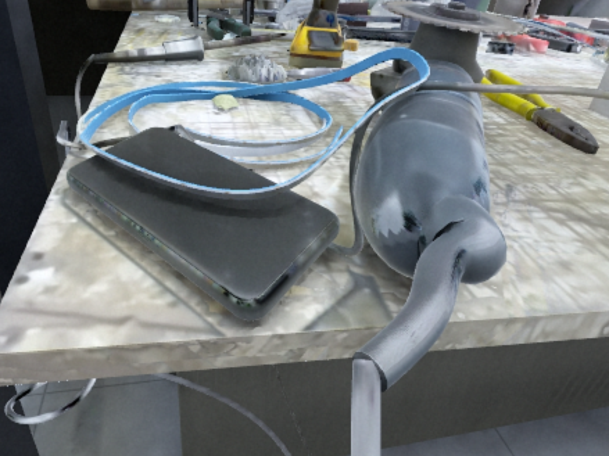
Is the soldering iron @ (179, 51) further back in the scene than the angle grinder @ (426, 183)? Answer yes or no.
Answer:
yes
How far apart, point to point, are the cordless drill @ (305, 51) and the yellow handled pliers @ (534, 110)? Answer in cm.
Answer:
24.9 centimeters
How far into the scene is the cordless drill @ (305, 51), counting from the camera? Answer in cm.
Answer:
53.3 centimeters
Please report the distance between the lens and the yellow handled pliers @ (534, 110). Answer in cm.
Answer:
45.3 centimeters
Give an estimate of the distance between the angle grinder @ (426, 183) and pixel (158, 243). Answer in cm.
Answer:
12.1 centimeters
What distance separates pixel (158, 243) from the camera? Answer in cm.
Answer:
21.0 centimeters
